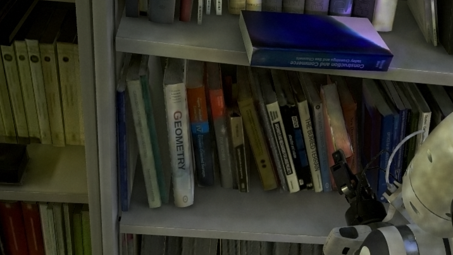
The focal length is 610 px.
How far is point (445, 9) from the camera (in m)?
1.07
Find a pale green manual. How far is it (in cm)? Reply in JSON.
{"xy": [142, 122], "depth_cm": 110.3}
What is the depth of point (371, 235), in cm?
93.5
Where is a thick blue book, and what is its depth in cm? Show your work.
Location: (356, 50)
Opposite edges: (242, 37), (387, 46)
Span in the image = √((387 − 242)² + (46 − 37)²) = 145 px
Real span ≈ 23.5 cm
Distance from the camera = focal length × real span ÷ span in the image = 610 × 23.5 ÷ 145 = 98.9 cm
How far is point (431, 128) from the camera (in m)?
1.30
